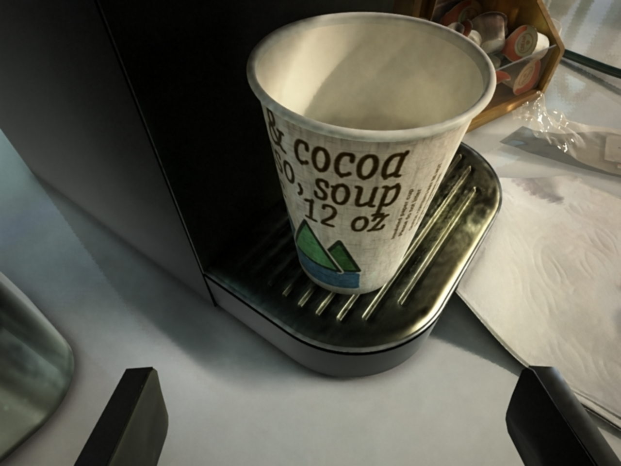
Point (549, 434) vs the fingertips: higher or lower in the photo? lower
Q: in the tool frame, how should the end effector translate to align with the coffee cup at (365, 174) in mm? right 11 / up 33
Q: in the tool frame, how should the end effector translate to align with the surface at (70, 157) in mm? left 151 / up 6
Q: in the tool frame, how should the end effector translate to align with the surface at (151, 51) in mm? left 63 / up 69
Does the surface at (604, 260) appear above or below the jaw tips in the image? above
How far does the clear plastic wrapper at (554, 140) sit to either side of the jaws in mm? right 199
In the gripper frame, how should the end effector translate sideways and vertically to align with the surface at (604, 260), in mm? right 196 / down 69
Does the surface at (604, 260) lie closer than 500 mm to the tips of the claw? yes
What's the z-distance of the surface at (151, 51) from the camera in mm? 141
